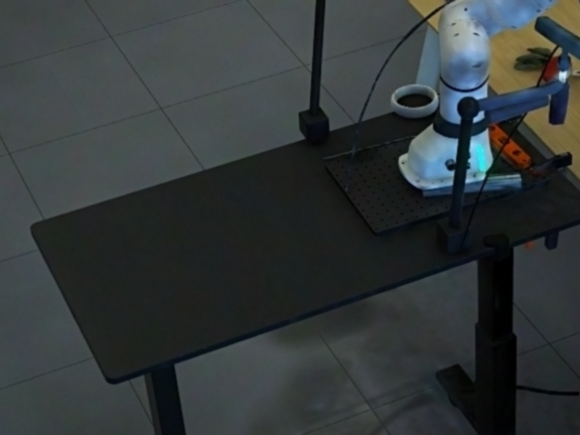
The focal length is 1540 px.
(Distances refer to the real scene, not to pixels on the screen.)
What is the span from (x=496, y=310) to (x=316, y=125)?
69.6 cm

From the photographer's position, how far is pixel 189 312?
11.018ft

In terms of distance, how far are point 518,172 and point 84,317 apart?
3.514 ft

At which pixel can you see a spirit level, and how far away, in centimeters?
(512, 155), 368.3 centimeters

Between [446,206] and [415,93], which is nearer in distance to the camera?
[446,206]

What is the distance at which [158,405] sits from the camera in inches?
144.92

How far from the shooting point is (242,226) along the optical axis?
11.765 ft

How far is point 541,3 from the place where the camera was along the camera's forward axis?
3337 millimetres

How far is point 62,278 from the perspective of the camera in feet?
11.40

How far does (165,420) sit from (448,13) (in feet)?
3.88

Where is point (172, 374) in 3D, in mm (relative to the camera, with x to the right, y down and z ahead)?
(-278, 372, 3644)

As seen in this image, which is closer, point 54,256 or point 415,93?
point 54,256

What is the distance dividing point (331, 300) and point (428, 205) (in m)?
0.38

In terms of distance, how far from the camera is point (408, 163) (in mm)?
3644

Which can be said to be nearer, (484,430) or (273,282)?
(273,282)

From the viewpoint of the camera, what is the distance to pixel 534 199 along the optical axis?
3596 millimetres

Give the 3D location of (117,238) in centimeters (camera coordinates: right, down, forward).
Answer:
(-40.3, 4.8, 357.9)

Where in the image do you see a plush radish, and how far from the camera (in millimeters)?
[531,62], 4081 millimeters

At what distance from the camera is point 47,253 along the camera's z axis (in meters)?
3.55
